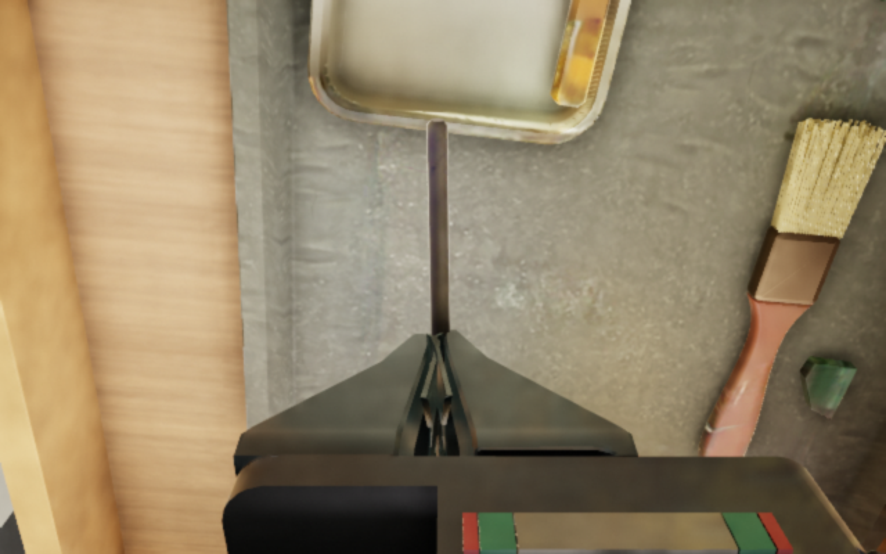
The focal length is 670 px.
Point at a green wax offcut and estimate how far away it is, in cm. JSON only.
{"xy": [828, 387], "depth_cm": 27.8}
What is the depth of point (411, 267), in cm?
25.8
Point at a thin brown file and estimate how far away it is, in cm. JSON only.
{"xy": [432, 157], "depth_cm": 13.6}
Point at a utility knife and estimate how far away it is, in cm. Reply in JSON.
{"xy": [572, 54], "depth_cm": 21.0}
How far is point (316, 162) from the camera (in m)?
0.238
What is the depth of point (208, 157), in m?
0.240
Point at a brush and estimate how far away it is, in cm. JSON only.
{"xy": [846, 153], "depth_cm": 22.9}
